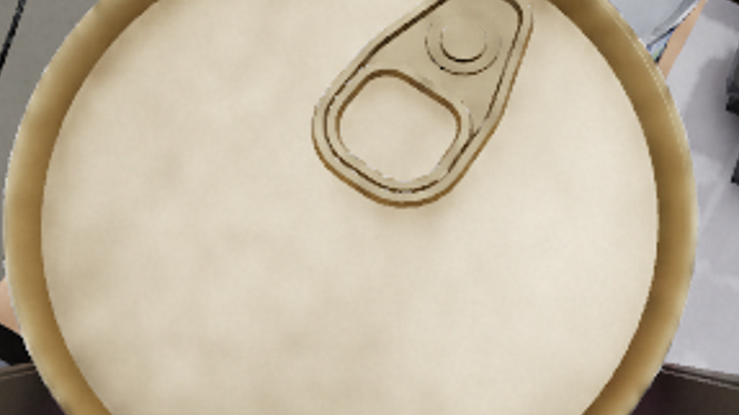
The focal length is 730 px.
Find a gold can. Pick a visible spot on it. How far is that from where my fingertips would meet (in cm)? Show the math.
Where the fingertips would meet: at (344, 381), depth ≈ 10.6 cm
Gold can: at (614, 39), depth ≈ 9.5 cm
Forward = object depth - fingertip depth = 9.5 - 10.6 = -1.1 cm
Right of the fingertips ≈ 3.5 cm
Down from the fingertips ≈ -4.5 cm
Distance = √(forward² + right² + down²) = √((-1.1)² + 3.5² + (-4.5)²) = 5.8 cm
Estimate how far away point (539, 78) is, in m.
0.096
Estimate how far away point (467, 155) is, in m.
0.091
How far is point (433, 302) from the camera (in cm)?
8.9
